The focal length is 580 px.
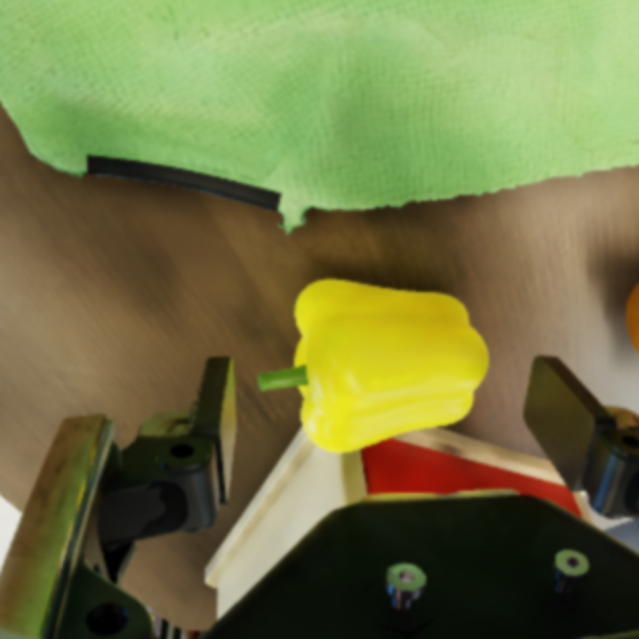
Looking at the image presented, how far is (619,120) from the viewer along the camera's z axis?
0.481 ft

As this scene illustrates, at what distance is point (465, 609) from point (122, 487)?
0.067 metres

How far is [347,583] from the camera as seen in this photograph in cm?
7.8

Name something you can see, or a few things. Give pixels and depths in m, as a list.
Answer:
- yellow bell pepper [390, 384]: 0.153 m

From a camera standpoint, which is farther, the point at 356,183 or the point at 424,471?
the point at 424,471

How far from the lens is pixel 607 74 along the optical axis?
138 mm

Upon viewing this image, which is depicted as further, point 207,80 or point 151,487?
point 207,80

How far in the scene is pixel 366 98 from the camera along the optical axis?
0.455 ft

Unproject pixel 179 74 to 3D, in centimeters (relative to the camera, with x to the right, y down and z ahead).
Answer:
(-3.3, -6.2, 13.2)

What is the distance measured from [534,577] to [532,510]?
18 mm

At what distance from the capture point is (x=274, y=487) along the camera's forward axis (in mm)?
229

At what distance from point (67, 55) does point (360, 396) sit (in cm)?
11.7

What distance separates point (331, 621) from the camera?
71 mm

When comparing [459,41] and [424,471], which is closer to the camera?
[459,41]

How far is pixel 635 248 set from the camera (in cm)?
18.0

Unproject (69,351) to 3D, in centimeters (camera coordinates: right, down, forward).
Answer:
(-8.8, 1.0, 19.0)

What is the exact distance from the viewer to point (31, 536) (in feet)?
0.241

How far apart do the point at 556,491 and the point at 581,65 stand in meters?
0.180
